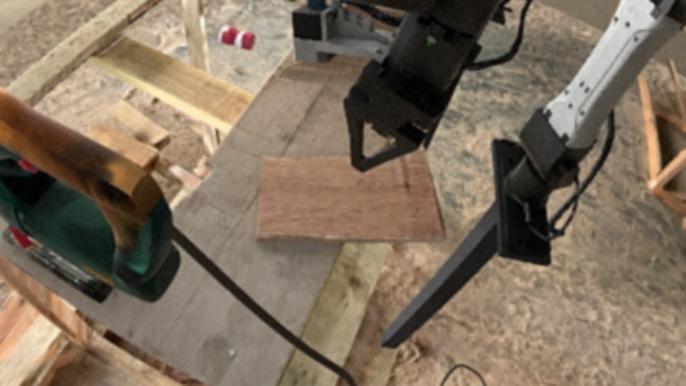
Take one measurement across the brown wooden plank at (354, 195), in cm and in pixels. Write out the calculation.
Physical size ≈ 20.5 cm
Edge pixels: (259, 198), (435, 194)
Apparent size = √((435 − 259)² + (198 − 194)²) = 176 px
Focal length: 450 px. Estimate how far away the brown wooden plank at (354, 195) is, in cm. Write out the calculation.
Distance from the camera = focal length × physical size / apparent size = 450 × 20.5 / 176 = 52.4 cm
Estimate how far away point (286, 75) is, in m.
0.642
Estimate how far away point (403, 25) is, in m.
0.322
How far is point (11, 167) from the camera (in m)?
0.314
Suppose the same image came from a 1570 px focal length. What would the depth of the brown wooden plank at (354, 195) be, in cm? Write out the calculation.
Distance from the camera = focal length × physical size / apparent size = 1570 × 20.5 / 176 = 182.9 cm
